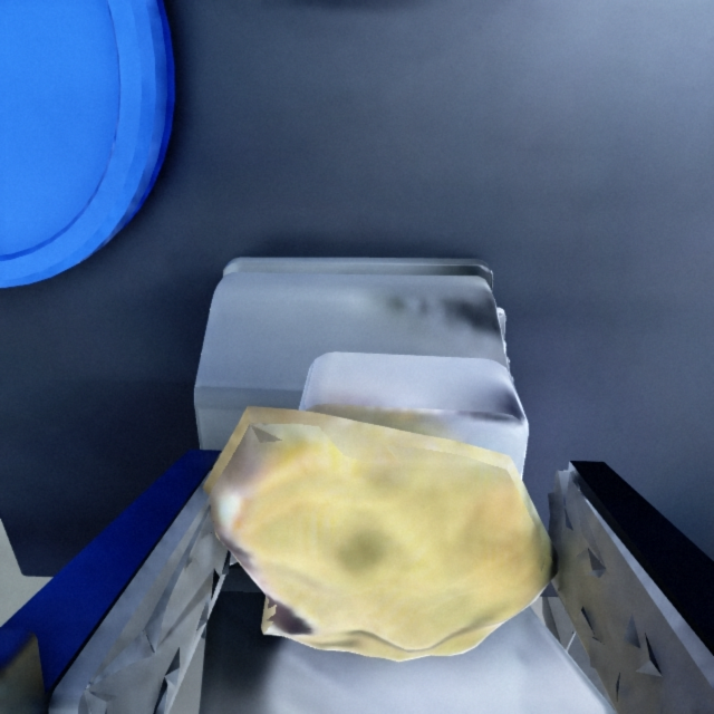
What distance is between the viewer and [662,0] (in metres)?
0.107

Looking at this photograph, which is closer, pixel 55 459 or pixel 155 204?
pixel 155 204

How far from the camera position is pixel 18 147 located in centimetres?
11.6

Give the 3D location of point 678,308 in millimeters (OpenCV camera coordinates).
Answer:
(78, -12, 135)

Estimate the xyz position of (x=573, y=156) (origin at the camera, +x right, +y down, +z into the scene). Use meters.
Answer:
(0.047, -0.043, 0.121)

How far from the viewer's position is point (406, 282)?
0.400ft

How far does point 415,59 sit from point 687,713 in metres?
0.114

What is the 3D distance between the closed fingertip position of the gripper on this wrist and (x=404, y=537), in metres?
0.014

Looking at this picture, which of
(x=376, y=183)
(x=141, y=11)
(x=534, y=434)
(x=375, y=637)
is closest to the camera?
(x=375, y=637)

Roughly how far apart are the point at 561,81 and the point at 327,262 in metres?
0.061

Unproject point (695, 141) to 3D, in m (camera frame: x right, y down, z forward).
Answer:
(0.071, -0.046, 0.118)

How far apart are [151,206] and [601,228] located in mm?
104

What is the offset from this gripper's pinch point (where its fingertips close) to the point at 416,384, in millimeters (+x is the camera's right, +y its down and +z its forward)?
(5, -16, 17)

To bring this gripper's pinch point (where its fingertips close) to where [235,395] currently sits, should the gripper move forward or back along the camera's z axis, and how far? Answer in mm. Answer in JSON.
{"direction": "forward", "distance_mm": 30}

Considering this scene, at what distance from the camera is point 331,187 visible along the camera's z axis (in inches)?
4.96

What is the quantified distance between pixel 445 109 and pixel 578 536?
0.091 meters

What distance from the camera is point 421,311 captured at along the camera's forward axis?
0.376 feet

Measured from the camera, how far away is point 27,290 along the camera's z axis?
0.141 m

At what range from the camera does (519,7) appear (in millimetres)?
109

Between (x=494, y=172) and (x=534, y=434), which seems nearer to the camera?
(x=494, y=172)

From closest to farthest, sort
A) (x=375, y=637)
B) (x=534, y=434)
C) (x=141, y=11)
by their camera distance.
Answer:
(x=375, y=637) < (x=141, y=11) < (x=534, y=434)

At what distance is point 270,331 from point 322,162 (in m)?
0.041

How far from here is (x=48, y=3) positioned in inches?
4.10

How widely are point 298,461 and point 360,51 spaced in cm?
9.1

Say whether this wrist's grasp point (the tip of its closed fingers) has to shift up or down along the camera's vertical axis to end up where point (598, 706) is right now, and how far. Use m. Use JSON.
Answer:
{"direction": "down", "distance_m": 0.044}

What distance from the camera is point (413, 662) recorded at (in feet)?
0.347
